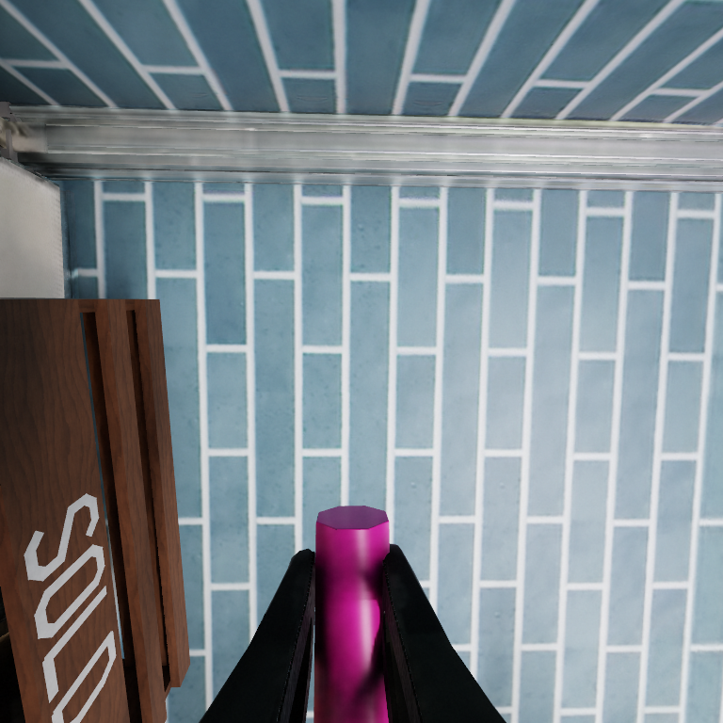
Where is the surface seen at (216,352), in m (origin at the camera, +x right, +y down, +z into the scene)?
(-0.125, -0.008, 0.306)

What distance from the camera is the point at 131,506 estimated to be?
7.40 inches

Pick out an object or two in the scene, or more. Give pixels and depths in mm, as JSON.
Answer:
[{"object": "rod", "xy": [340, 542], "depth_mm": 82}]

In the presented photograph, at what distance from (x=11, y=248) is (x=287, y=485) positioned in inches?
10.06

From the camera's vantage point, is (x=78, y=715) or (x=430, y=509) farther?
(x=430, y=509)

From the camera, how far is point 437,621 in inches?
2.59

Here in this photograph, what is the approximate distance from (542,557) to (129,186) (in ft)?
1.593

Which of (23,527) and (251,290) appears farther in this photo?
(251,290)

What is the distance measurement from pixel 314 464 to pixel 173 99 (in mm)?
296

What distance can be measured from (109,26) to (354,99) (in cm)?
14.1

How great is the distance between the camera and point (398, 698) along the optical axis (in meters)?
0.073

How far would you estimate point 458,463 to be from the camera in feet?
1.050

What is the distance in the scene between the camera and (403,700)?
0.073 m

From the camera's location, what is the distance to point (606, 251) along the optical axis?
0.312 m

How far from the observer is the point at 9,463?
120 mm

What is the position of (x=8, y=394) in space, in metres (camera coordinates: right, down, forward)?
(-0.118, 0.011, 0.120)

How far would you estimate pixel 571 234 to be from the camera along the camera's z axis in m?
0.309
